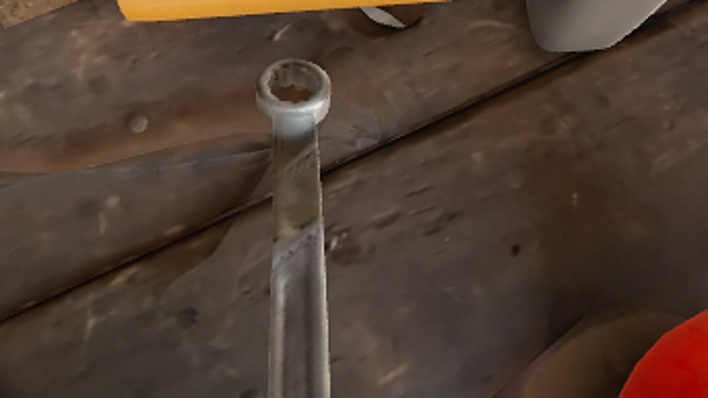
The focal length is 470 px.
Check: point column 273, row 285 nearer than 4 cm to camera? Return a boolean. False
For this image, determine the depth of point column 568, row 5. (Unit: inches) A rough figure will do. 10 in
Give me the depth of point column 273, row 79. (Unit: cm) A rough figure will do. 14 cm
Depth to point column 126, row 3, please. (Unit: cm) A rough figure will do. 21 cm
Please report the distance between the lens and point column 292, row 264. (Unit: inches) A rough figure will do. 4 in
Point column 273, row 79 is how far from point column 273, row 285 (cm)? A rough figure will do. 7 cm
